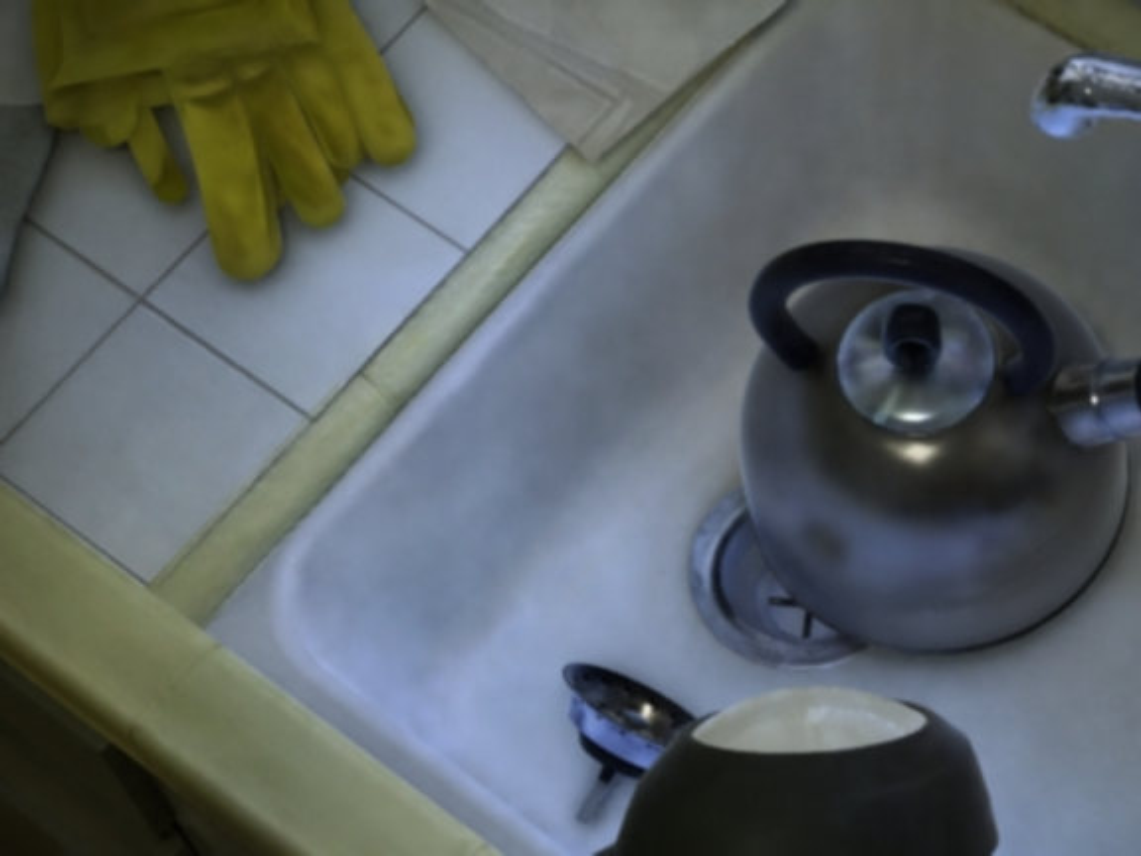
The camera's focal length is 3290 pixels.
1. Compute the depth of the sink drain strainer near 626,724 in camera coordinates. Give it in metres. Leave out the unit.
1.57
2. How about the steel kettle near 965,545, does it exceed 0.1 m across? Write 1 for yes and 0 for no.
1
